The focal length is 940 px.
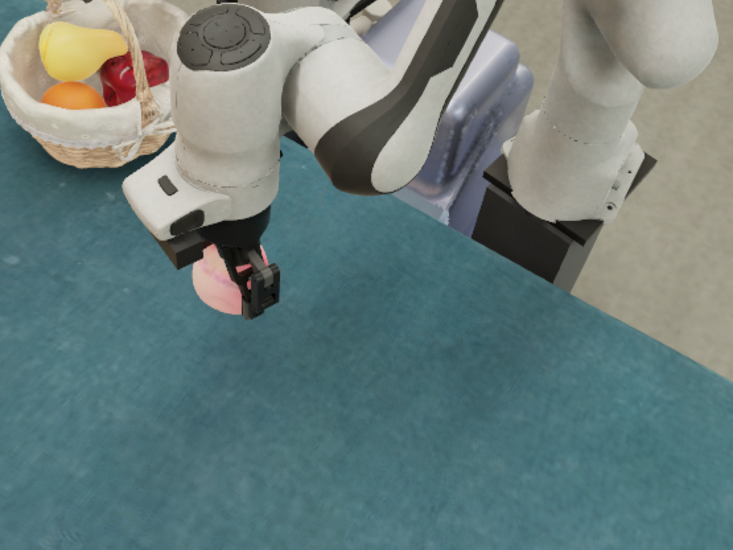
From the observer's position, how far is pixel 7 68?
1.136 metres

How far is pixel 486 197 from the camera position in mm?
1291

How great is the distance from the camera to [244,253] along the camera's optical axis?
35.73 inches

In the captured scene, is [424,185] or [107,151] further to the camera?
[424,185]

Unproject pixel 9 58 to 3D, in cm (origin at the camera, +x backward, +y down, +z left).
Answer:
(-114.8, -24.9, 40.6)

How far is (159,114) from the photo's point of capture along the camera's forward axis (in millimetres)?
1146

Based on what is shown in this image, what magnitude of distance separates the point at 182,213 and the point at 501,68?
2.327ft

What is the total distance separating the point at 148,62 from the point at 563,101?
1.708ft

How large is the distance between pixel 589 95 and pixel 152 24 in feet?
1.854

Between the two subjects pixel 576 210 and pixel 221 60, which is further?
pixel 576 210

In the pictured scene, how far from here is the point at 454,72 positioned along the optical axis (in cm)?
75.4

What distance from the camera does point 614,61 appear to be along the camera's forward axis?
1.074 m

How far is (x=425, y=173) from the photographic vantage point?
1.428 meters

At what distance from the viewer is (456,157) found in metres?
1.396

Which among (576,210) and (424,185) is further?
(424,185)

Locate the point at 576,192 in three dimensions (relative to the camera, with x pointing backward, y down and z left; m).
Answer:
(-1.206, -0.108, -0.273)

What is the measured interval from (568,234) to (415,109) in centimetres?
54.7

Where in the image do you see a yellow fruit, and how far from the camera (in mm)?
[69,52], 1163 mm
